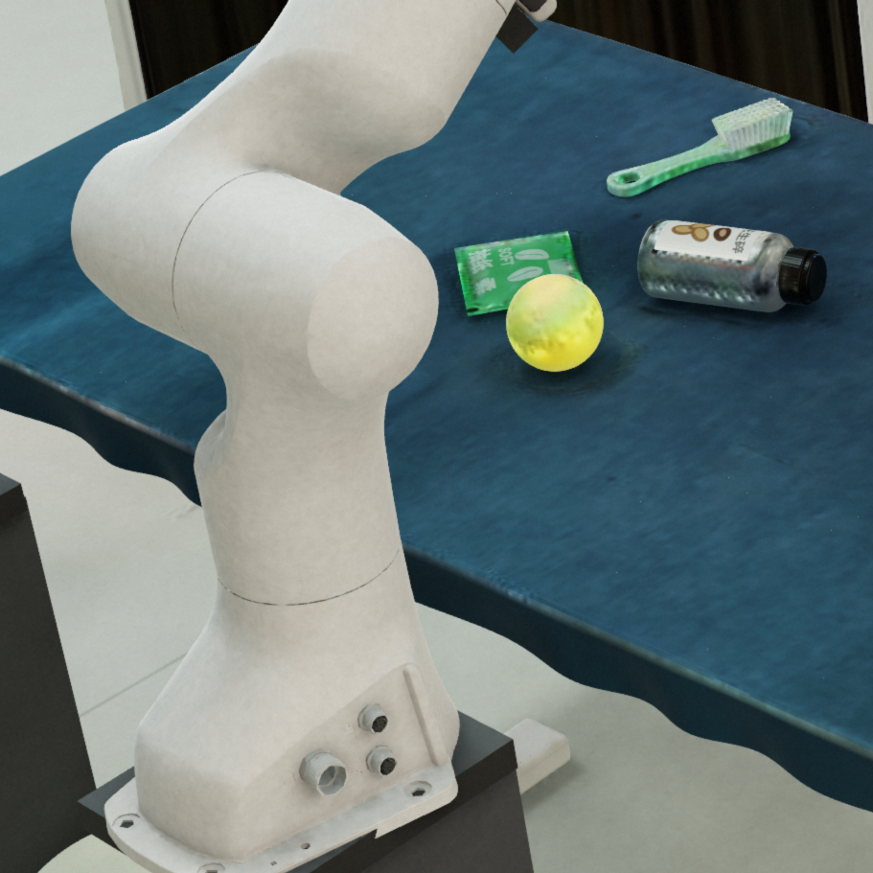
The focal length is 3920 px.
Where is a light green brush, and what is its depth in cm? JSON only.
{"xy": [751, 120], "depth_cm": 297.0}
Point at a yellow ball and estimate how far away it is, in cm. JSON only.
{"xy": [573, 331], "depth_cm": 270.6}
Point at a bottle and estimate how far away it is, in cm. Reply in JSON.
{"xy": [696, 272], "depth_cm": 276.3}
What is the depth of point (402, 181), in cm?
302.9
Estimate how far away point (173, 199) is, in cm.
217.7
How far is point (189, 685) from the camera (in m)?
2.29
